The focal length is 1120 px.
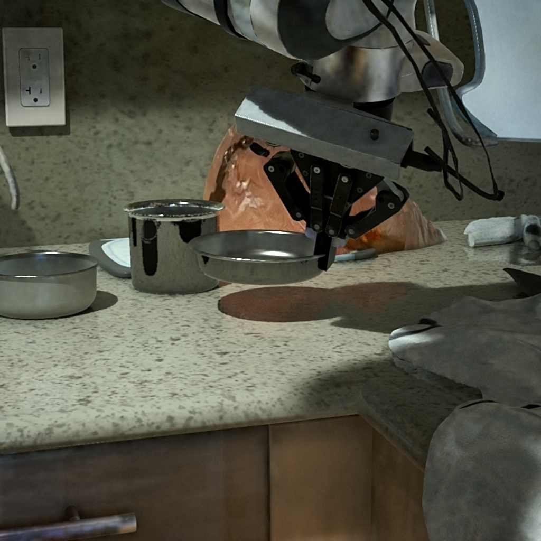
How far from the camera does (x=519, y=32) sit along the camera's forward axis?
45.68 inches

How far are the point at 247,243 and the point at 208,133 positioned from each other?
1.139 ft

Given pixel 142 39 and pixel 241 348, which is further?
pixel 142 39

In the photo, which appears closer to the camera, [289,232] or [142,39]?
[289,232]

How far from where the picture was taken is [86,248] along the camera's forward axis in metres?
1.34

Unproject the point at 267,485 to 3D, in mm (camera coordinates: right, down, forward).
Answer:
(-3, 163, 852)

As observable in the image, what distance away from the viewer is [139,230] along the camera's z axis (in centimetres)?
110.2

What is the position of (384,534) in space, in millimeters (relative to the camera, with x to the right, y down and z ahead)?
(88, 202, 859)

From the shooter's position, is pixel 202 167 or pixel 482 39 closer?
pixel 482 39

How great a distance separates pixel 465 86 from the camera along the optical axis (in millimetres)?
1124

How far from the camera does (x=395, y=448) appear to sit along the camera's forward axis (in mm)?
827

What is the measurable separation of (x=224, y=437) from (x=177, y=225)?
0.31 metres

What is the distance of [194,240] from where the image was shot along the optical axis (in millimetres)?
1035

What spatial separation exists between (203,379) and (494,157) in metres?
0.80

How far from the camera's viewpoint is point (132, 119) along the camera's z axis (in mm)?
1363

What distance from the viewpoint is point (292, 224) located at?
4.102ft

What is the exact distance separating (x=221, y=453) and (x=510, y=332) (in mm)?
255
